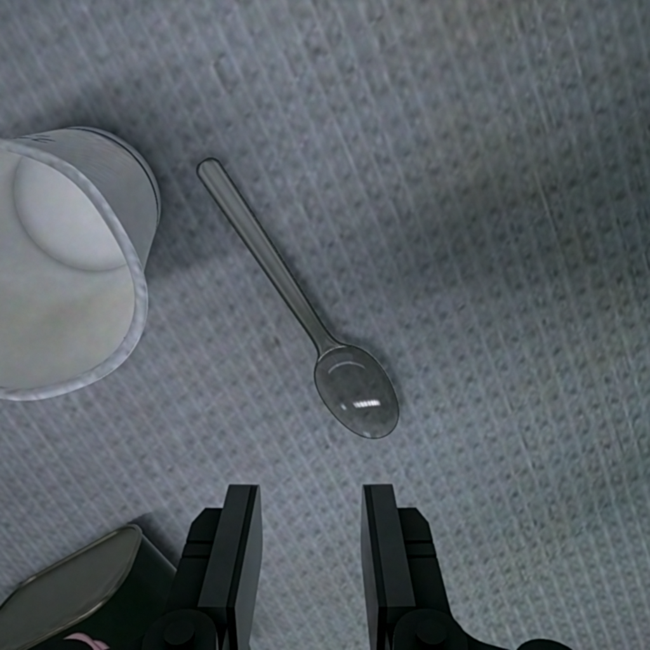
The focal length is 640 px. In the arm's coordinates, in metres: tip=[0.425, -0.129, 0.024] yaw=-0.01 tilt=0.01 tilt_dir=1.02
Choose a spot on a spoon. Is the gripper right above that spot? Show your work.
Spoon: pixel (340, 383)
Going straight down, the gripper lands at: (316, 322)
Error right in the picture ~ 0.010 m
Error up in the picture ~ -0.031 m
Picture right, in the arm's axes = (cos(yaw), sin(yaw)) = (cos(-0.01), sin(-0.01)) = (1.000, -0.010)
Picture up, in the arm's axes = (-sin(yaw), cos(yaw)) = (0.010, 1.000)
Move = error right * picture right + error up * picture up = 0.010 * (1.000, -0.010) + (-0.031) * (0.010, 1.000) = (0.010, -0.031) m
Target = tip + move = (0.425, -0.129) + (0.010, -0.031) = (0.435, -0.160) m
Length of the move = sqrt(0.010**2 + (-0.031)**2) = 0.033 m
Lined up (within 0.02 m)? 0.033 >= 0.02, so no
